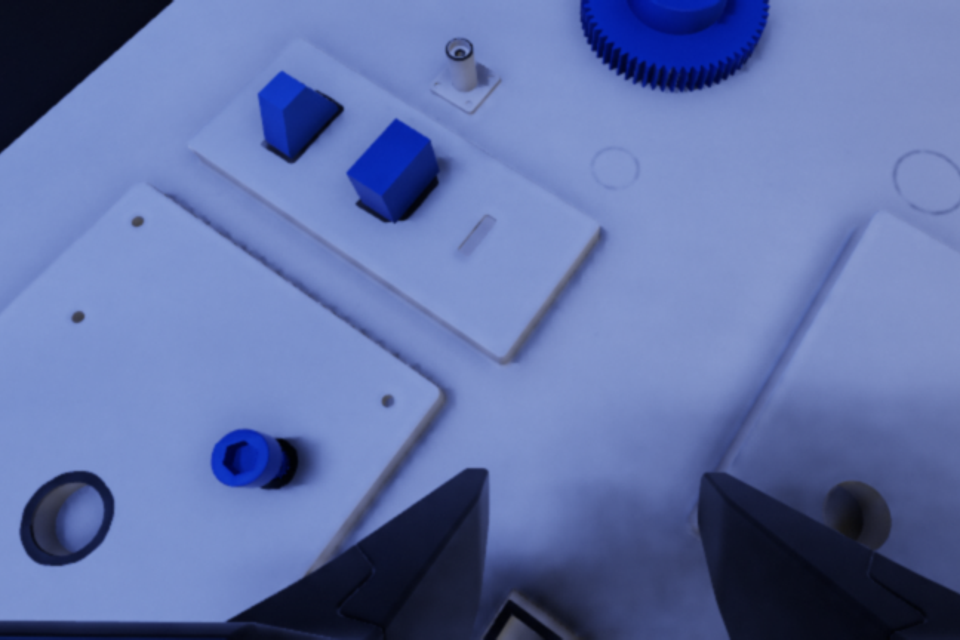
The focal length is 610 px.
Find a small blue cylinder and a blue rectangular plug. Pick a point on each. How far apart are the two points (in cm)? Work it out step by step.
Small blue cylinder: at (237, 455), depth ≈ 14.1 cm
Blue rectangular plug: at (385, 160), depth ≈ 16.3 cm
Gap across the image ≈ 7.9 cm
Depth gap = 16.3 − 14.1 = 2.2 cm
Straight-line distance = √(gap across the image² + depth gap²) = √(7.9² + 2.2²) = 8.2 cm
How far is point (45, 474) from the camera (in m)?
0.15
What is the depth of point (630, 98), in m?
0.20
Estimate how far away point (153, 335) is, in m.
0.16
